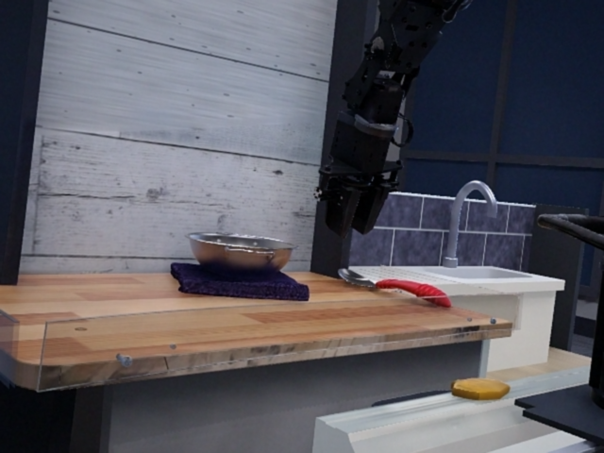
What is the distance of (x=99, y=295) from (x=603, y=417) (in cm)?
34.8

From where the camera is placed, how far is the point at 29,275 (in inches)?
22.22

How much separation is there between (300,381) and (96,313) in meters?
0.14

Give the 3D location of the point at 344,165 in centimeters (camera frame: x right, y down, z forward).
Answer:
(3.8, -5.4, 61.9)

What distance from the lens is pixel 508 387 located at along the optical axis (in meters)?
0.35

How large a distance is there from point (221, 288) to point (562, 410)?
0.30 m

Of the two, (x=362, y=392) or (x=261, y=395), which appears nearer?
(x=261, y=395)

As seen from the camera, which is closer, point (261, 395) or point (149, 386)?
point (149, 386)

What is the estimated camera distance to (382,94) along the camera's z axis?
585 millimetres

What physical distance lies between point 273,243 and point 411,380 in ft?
0.61

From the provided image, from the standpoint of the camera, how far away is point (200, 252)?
1.876 ft

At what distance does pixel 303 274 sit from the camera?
2.413 ft

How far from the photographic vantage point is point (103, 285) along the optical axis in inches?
21.71

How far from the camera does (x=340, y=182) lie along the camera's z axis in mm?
615

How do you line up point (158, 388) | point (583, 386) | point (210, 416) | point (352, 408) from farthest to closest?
point (352, 408)
point (210, 416)
point (158, 388)
point (583, 386)

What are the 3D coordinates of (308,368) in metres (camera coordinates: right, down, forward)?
(0.004, 0.095, 0.462)

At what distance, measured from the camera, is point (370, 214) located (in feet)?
2.12

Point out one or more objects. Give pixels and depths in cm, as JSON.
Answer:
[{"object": "silver metal bowl", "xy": [237, 260], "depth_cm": 56.0}, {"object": "spoon", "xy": [407, 285], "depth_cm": 63.0}]
